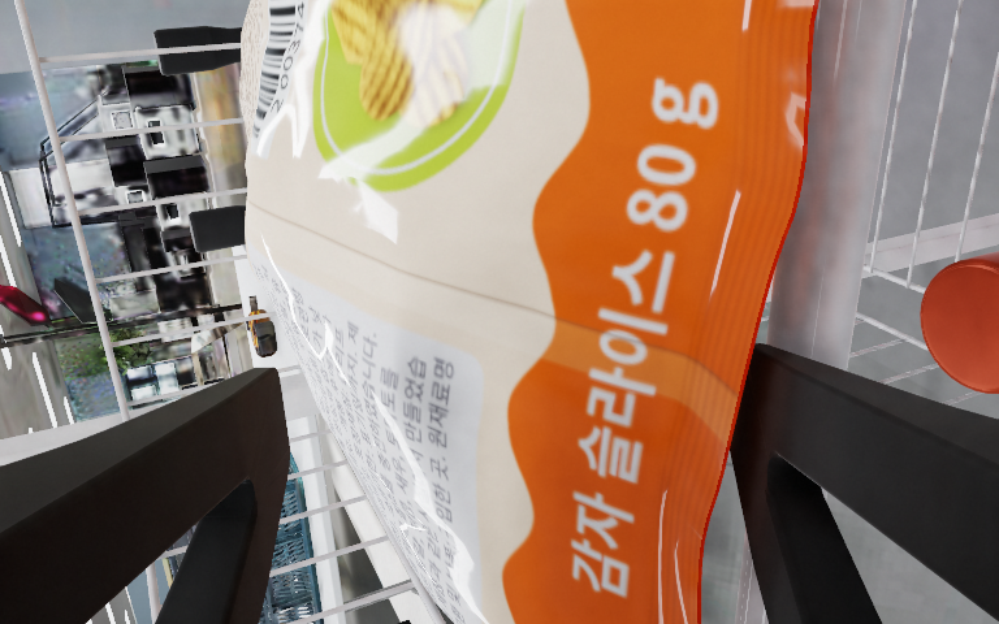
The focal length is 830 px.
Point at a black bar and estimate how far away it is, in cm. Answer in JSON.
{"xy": [207, 235], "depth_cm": 140.5}
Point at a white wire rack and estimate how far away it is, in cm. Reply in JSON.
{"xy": [827, 251], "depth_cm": 9.6}
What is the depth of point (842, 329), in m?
0.10
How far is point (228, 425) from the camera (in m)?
0.08
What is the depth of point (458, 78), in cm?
10.7
